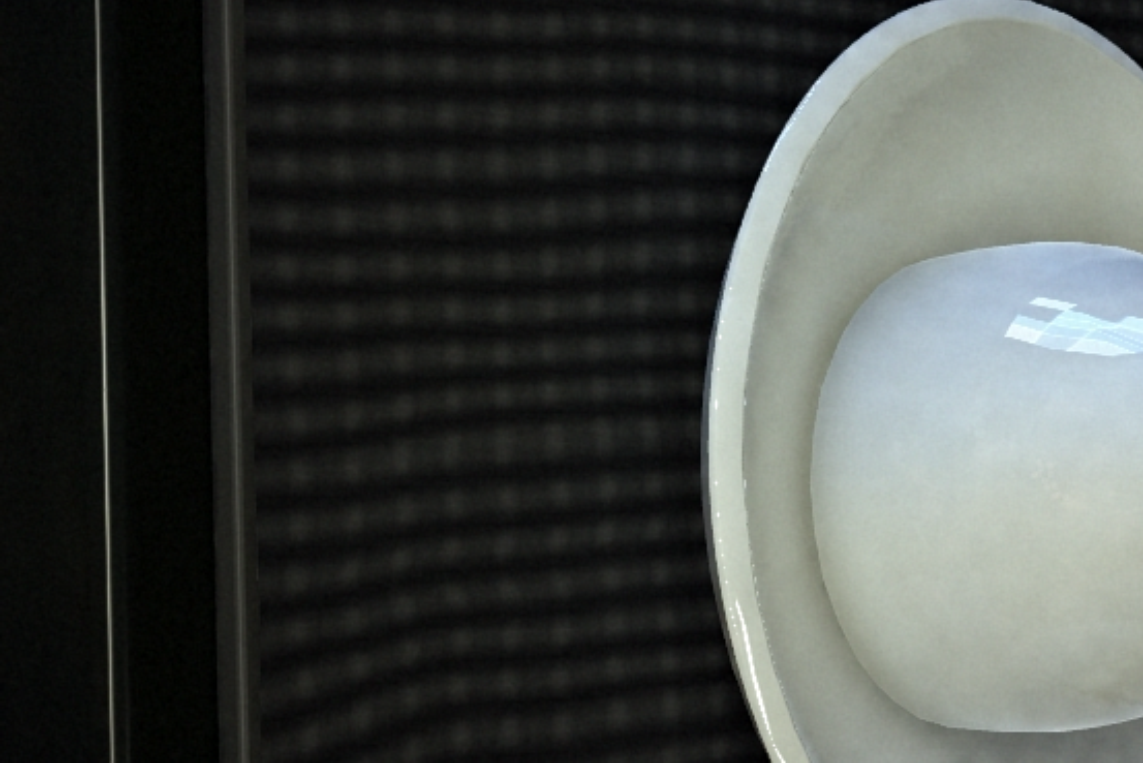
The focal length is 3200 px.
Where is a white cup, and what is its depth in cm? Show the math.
Pixel: (972, 553)
Endpoints: (1089, 244), (1089, 727)
Apparent size = 727 - 244 = 483 px
Physical size ≈ 5.8 cm
Distance from the camera = focal length * physical size / apparent size = 3200 * 5.8 / 483 = 38.4 cm
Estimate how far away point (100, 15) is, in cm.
32.2
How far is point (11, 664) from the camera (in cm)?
32.5
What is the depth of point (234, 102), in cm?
33.0
